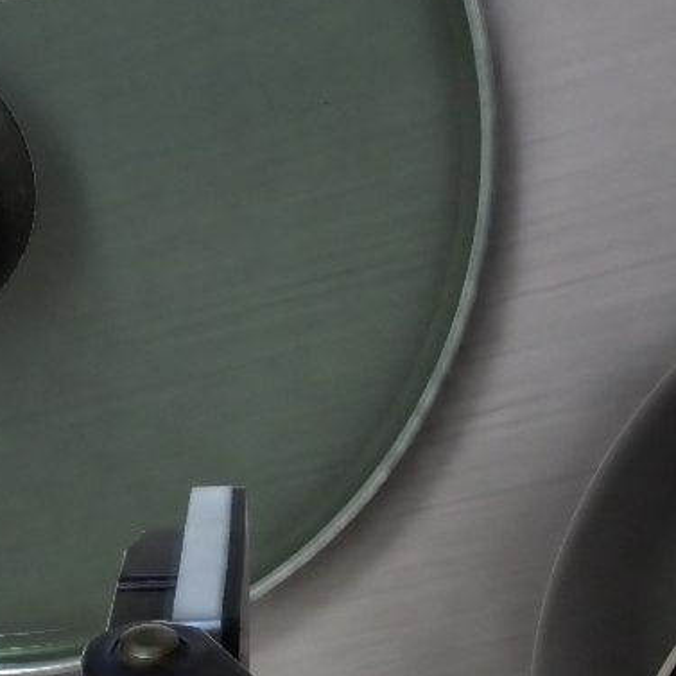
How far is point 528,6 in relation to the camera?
0.29 meters

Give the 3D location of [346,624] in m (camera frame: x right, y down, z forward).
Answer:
(0.002, 0.071, 0.327)

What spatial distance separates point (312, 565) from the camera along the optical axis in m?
0.32

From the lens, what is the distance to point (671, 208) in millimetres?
298

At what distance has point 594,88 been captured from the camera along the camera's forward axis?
11.44 inches

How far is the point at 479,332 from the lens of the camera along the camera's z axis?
1.003 ft

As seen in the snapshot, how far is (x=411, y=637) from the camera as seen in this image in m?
0.33

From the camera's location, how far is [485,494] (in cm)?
31.7

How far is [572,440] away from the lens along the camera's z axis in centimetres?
31.3

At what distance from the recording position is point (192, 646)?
4.52 inches

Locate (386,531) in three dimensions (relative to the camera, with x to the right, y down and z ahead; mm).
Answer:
(12, 47, 320)

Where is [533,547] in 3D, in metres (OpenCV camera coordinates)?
(0.047, 0.050, 0.321)
